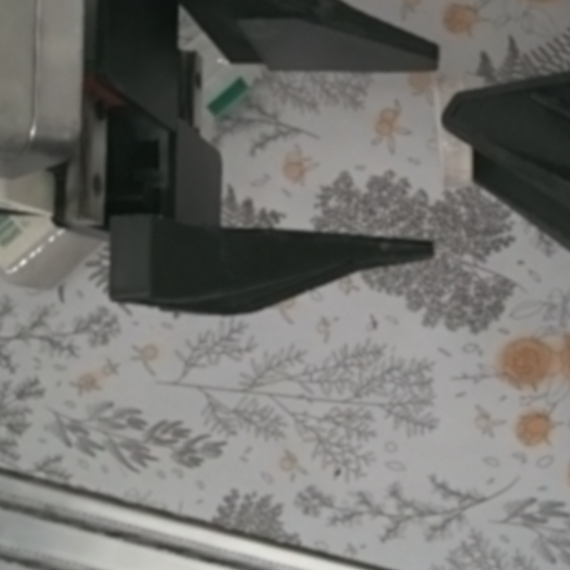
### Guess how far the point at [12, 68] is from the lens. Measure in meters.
Its depth is about 0.156 meters.

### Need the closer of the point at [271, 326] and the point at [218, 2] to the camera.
The point at [218, 2] is nearer the lens.

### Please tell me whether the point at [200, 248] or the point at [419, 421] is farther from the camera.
The point at [419, 421] is further.

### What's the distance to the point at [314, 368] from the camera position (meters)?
Roughly 0.487 meters from the viewpoint.

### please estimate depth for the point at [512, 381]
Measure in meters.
It's 0.465 meters away.

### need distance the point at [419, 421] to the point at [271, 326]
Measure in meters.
Roughly 0.105 meters in a straight line.

